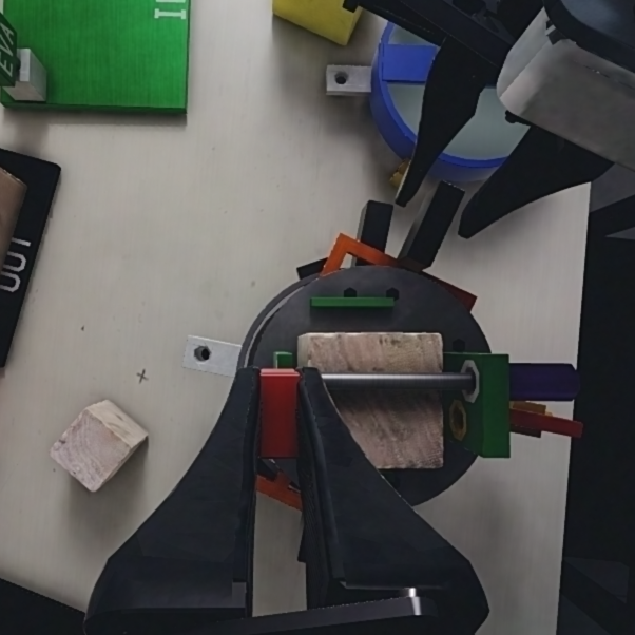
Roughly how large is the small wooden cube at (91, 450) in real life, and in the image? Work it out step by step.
Actual span ≈ 5.3 cm
Edge pixels: (71, 474), (124, 412)
Apparent span = sqrt((124 - 71)^2 + (474 - 412)^2) = 82 px
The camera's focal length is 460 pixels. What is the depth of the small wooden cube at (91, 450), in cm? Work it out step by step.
Depth = focal length * actual span / apparent span = 460 * 5.3 / 82 = 29.7 cm
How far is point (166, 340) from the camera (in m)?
0.332
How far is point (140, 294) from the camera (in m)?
0.332
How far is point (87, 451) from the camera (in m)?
0.290
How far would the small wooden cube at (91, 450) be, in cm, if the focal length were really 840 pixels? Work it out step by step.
Depth = focal length * actual span / apparent span = 840 * 5.3 / 82 = 54.3 cm
